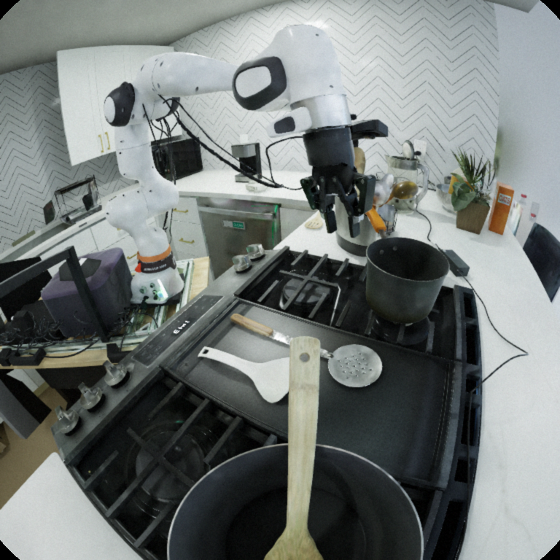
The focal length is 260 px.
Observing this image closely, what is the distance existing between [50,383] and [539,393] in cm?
166.6

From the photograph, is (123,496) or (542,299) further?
(542,299)

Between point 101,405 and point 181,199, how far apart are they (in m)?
1.560

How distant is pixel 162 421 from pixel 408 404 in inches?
15.97

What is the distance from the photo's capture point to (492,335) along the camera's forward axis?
451 millimetres

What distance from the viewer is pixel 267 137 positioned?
1.772 meters

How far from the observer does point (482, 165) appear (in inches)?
45.14

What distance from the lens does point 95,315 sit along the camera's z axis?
2.174 ft

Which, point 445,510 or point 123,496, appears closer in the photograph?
point 445,510

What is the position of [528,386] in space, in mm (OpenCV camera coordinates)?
(491, 210, 325)

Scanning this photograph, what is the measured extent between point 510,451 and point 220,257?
1.786 m

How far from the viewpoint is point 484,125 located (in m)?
1.012

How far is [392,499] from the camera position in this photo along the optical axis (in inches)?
5.91

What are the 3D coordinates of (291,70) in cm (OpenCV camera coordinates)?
(1.6, -29.5, 28.9)

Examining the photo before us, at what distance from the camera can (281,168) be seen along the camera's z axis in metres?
1.866

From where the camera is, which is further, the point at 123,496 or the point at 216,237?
the point at 216,237

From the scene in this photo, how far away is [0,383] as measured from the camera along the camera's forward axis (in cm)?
61.1
